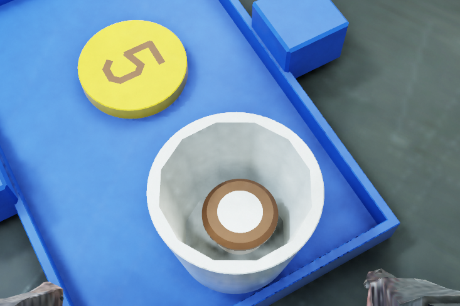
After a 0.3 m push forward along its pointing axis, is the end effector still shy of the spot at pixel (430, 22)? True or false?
false

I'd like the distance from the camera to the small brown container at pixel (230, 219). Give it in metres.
roughly 0.178 m

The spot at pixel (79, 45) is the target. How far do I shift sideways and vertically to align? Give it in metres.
left by 0.050 m / up by 0.037 m

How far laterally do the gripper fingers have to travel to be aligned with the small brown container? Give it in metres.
right by 0.004 m

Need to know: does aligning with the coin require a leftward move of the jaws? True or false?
true

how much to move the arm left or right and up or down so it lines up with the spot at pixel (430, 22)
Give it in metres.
right by 0.080 m / up by 0.044 m

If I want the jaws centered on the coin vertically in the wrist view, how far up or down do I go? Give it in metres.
up by 0.036 m

